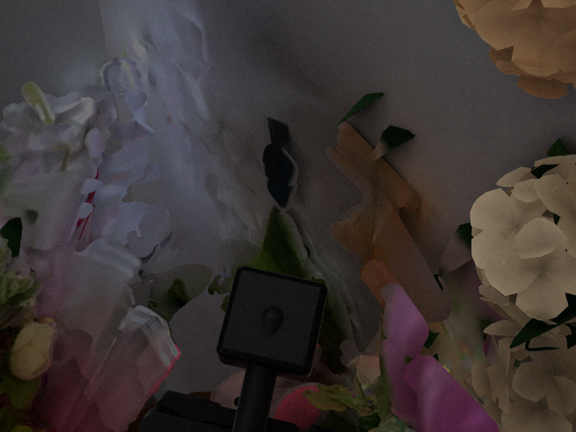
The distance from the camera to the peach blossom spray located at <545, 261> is 25 cm.
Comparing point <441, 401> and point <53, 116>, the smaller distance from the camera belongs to point <441, 401>.
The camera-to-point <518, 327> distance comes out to 30 cm.
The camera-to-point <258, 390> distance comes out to 34 cm.
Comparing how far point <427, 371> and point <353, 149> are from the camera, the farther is point <353, 149>.
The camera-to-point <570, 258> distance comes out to 24 cm.
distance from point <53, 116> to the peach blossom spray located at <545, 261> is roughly 31 cm
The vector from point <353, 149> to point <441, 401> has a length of 18 cm.
